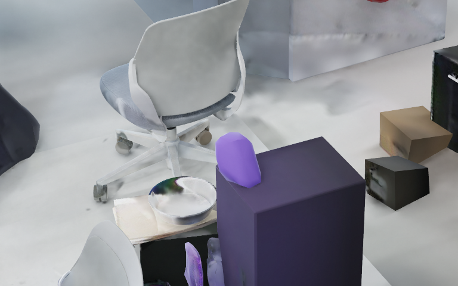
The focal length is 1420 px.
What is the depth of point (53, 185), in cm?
562.4
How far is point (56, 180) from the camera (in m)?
5.652
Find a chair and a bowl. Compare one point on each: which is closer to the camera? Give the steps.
Chair: at (147, 95), depth ≈ 514.4 cm
Bowl: at (197, 203), depth ≈ 453.4 cm
Depths: 453.4 < 514.4
Closer to the camera: bowl
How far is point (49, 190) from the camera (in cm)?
559.6
